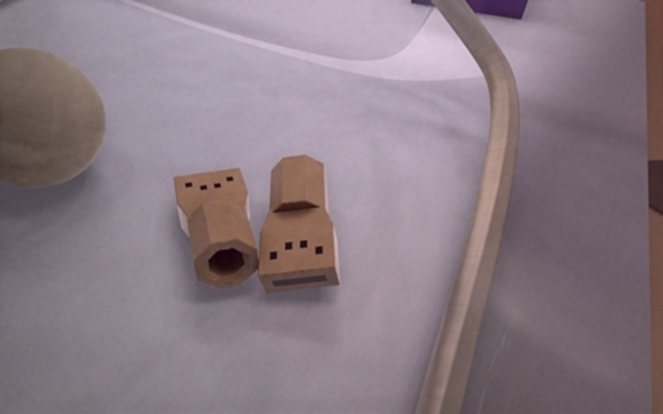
### Estimate depth: the light-brown faceted block at (228,259).
Approx. 14.3 centimeters.

### Could you estimate how far pixel (316,284) is from the camera?
Approx. 13.7 centimeters.

### please estimate depth for pixel (490,89)
Approx. 18.5 centimeters.

### Along the viewing direction, how far away is pixel (2,124)?
Approx. 13.4 centimeters.

### Estimate the distance between the camera and pixel (49,129).
Approx. 13.9 centimeters.

### What distance separates the light-brown faceted block at (228,259) from pixel (49,129)?
Approx. 5.8 centimeters.

### Estimate the true distance between pixel (461,264) and pixel (316,284).
Approx. 3.9 centimeters.

